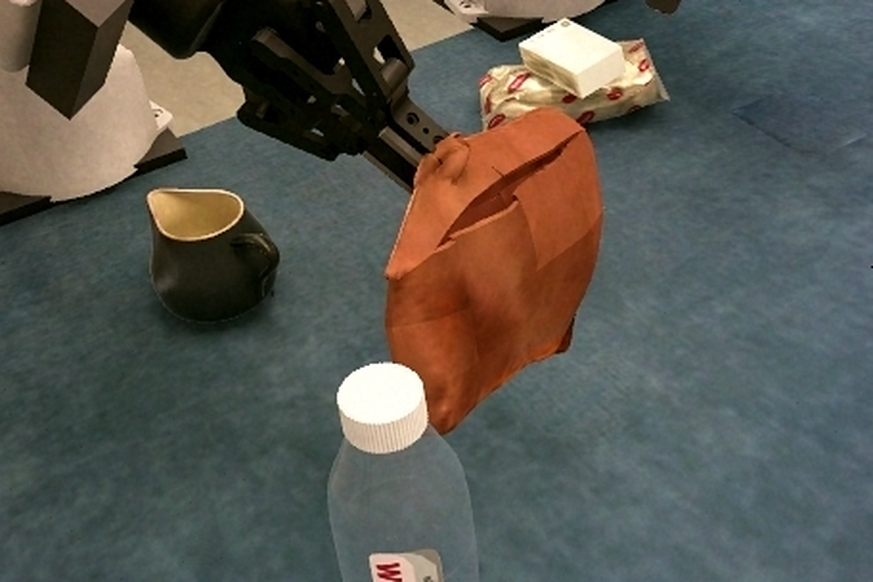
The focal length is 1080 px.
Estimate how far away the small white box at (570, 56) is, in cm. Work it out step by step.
Actual size ≈ 8.0 cm
Opposite edges: (530, 37), (614, 78)
Size in pixels = √((614 - 530)² + (78 - 37)²) = 93 px
Depth = focal length × actual size / size in pixels = 1080 × 8.0 / 93 = 92.9 cm
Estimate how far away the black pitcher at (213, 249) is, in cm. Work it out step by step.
Actual size ≈ 9.7 cm
Opposite edges: (210, 189), (217, 321)
Size in pixels = √((217 - 210)² + (321 - 189)²) = 132 px
Depth = focal length × actual size / size in pixels = 1080 × 9.7 / 132 = 79.4 cm
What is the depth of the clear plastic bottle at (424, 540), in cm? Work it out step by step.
Actual size ≈ 5.3 cm
Opposite edges: (337, 552), (474, 534)
Size in pixels = √((474 - 337)² + (552 - 534)²) = 138 px
Depth = focal length × actual size / size in pixels = 1080 × 5.3 / 138 = 41.5 cm
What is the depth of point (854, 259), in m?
0.735
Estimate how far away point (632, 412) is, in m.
0.651
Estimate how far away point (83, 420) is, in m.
0.707
